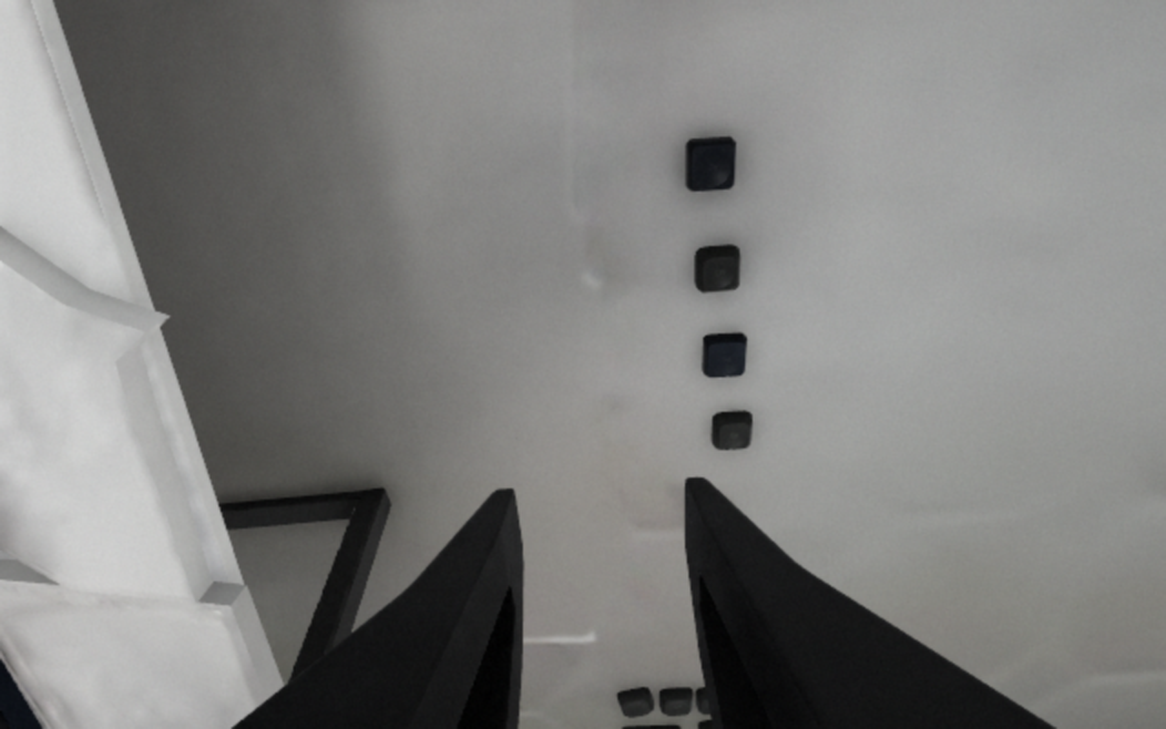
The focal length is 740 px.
the dark grey keycap located at <727, 261> z distance from camera = 11.1 inches
the number keycap located at <715, 356> z distance from camera = 11.9 inches
the dark grey keycap located at <727, 261>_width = 0.7 inches
